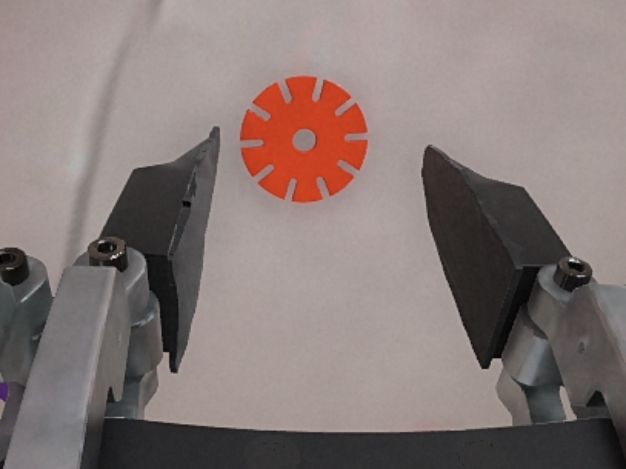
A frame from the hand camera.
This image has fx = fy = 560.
Ignoring left-right and up-down, how far ahead of the fingers along the gripper's axis is the orange notched disc, in cm?
0.9 centimeters

Does the orange notched disc appear on the left or right relative to the tool tip?
left

What vertical correction in the tool frame aligns the tool tip with the orange notched disc, in cm?
0.1 centimeters up

How far forward, along the gripper's axis, is point 331,88 from the tips of the jaws, in cm?
1.2 centimeters

Gripper needs to face point 331,88. What's the shift across and up/down, in cm?
0.3 centimeters right; 1.1 centimeters up

How should the jaws travel relative to themselves to get to point 356,109, in cm?
1.0 centimeters right; 0.6 centimeters up; 1.1 centimeters forward

